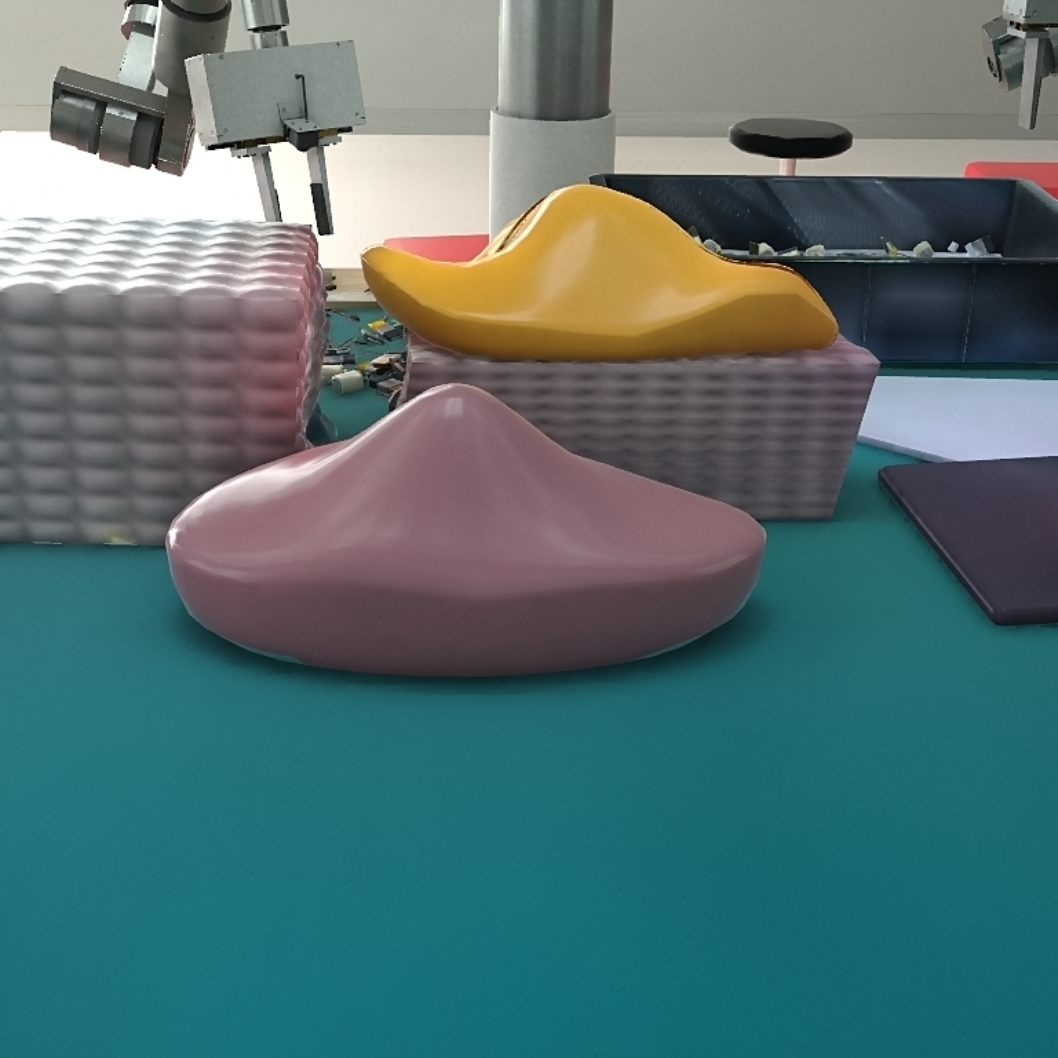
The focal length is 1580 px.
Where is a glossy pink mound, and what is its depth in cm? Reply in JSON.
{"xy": [283, 566], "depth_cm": 92.7}
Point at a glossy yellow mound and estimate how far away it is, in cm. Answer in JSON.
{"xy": [557, 307], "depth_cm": 110.7}
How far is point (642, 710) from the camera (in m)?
0.928
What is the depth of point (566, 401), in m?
1.124
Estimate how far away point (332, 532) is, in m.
0.932
